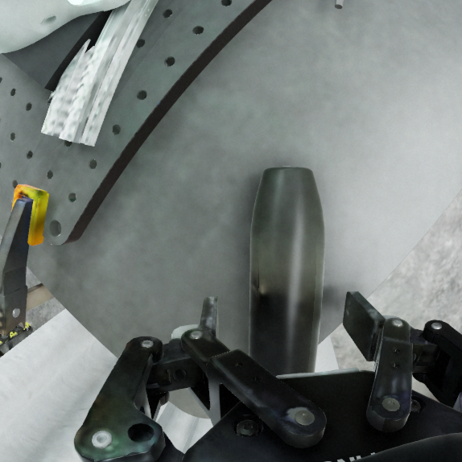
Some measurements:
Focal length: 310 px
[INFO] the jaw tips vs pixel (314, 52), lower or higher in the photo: lower
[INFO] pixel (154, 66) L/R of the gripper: left
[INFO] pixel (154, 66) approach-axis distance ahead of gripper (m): 0.023
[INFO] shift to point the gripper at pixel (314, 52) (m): 0.022 to the right, 0.148 up
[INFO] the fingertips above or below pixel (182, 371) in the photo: above
